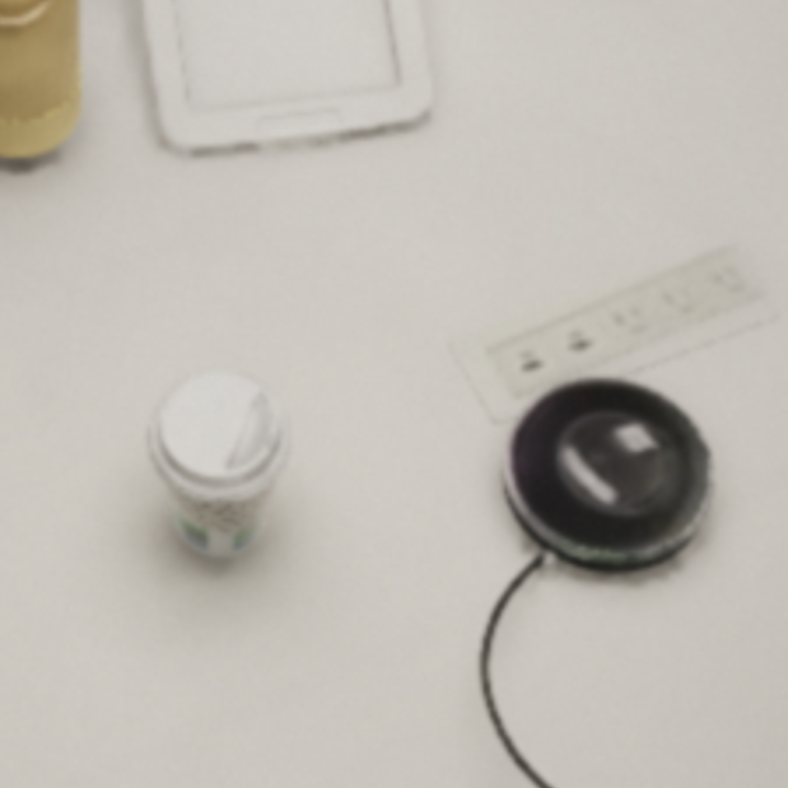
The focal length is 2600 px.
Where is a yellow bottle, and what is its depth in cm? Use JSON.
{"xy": [33, 113], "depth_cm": 185.0}
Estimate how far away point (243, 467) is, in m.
1.616
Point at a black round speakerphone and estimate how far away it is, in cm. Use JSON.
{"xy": [576, 495], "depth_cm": 169.3}
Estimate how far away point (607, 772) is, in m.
1.625
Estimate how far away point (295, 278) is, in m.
1.843
